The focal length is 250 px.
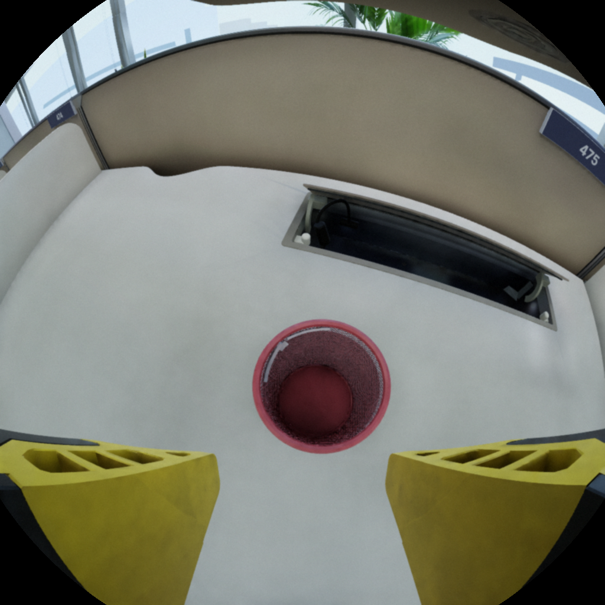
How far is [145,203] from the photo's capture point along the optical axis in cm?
40.8

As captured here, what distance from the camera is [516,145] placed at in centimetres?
23.9

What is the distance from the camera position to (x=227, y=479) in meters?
0.196

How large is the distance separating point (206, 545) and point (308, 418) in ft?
0.612

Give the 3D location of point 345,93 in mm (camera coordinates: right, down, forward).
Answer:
(68, -331, 291)

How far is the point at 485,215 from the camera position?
1.246 ft

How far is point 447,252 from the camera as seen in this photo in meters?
0.426

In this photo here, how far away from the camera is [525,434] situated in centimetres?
19.8

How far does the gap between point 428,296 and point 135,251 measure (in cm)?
45.2

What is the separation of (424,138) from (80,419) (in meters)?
0.659

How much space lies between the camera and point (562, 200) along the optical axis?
0.841 feet

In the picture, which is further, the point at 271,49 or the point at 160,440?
the point at 271,49

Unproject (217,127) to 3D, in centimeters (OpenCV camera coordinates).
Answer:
(-17.3, -35.8, 39.9)

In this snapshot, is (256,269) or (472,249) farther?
(472,249)

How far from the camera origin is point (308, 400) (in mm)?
237

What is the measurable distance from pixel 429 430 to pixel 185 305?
32.4 centimetres

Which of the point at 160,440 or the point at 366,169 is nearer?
the point at 160,440
